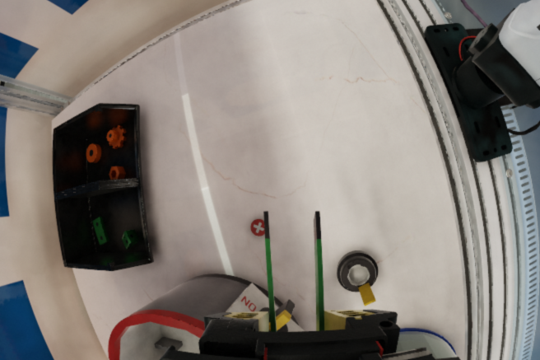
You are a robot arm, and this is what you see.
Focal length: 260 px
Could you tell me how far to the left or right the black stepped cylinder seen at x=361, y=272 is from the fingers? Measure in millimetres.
88mm right
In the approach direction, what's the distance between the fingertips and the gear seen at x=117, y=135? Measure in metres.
0.191m
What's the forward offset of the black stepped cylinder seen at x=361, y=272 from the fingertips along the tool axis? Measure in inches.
5.3in
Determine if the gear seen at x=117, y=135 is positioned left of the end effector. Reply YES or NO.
YES
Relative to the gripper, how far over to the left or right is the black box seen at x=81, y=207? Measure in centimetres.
37.4cm left
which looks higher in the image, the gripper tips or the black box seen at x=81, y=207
the black box seen at x=81, y=207
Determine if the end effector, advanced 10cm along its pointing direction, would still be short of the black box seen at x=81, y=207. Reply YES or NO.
YES
